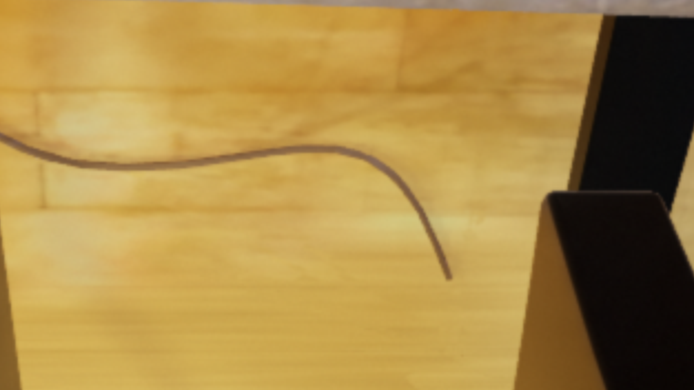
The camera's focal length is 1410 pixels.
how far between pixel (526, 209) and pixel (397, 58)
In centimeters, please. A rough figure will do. 22 cm
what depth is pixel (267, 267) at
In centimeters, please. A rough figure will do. 134 cm
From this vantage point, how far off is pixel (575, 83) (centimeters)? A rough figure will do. 122 cm
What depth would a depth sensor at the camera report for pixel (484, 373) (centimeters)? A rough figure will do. 147 cm
